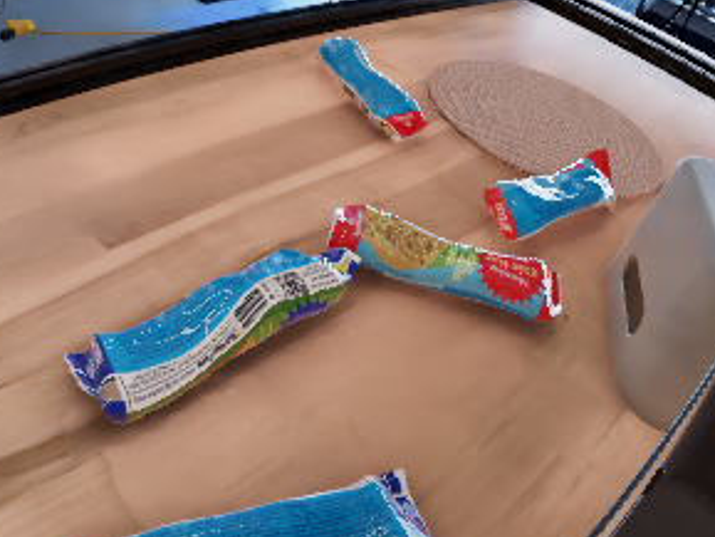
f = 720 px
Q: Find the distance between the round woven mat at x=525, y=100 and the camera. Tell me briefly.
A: It's roughly 55.8 cm from the lens.
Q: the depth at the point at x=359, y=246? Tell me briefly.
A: Roughly 33.5 cm.
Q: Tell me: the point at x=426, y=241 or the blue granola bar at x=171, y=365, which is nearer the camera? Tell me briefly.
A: The blue granola bar at x=171, y=365, I think.
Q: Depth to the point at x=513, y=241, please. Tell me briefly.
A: About 39.5 cm.
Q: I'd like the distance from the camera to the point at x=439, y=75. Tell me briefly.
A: The camera is 55.6 cm from the point at x=439, y=75.
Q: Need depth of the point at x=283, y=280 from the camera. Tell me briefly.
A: Estimated at 29.4 cm.
